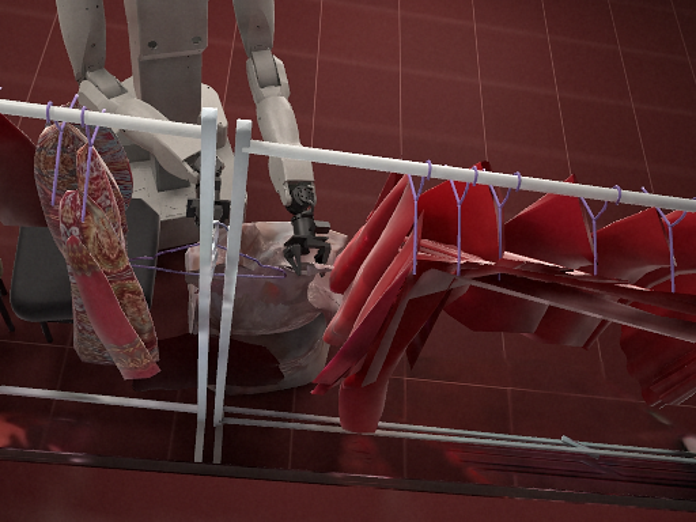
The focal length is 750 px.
Input: distance from camera to the point at 248,298?
Output: It's roughly 204cm from the lens.
Input: How far off is the red patterned garment @ 99,246 from whoever took this picture?
Output: I'd say 140cm.
Input: distance camera the point at 625,253
Output: That's 161cm.
